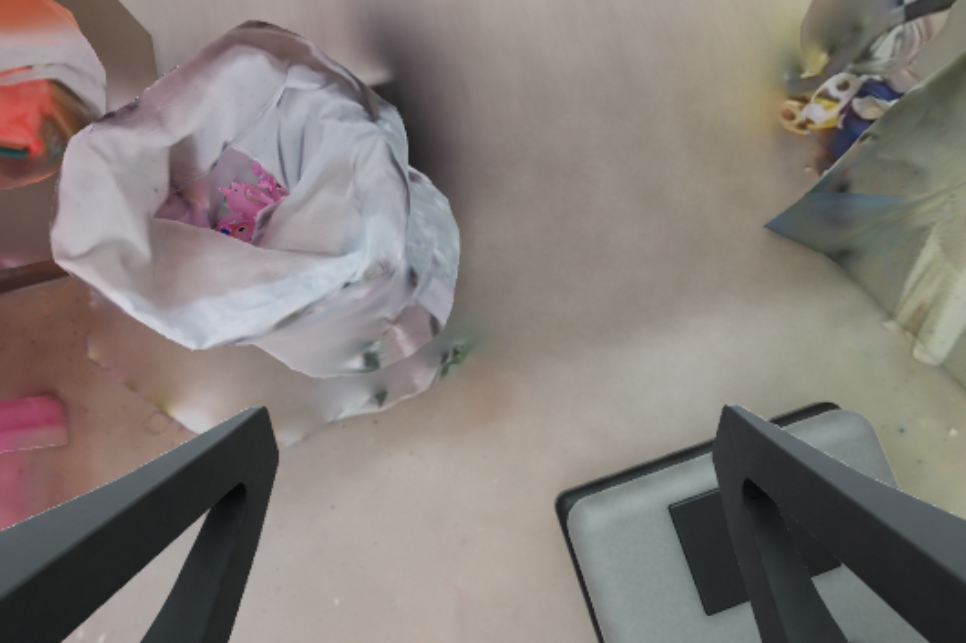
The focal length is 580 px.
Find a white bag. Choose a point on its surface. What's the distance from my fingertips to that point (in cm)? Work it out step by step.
Where the fingertips would meet: at (498, 430), depth: about 11.7 cm
White bag: at (310, 259), depth: about 69.7 cm
Ahead = object depth - fingertip depth = 69.7 - 11.7 = 58.0 cm
Right of the fingertips: about -25.1 cm
Down from the fingertips: about -8.8 cm
Distance = sqrt(ahead^2 + right^2 + down^2) = sqrt(58.0^2 + (-25.1)^2 + (-8.8)^2) = 63.8 cm
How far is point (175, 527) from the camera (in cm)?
8.2
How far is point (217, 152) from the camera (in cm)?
74.9
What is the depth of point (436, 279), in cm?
87.0
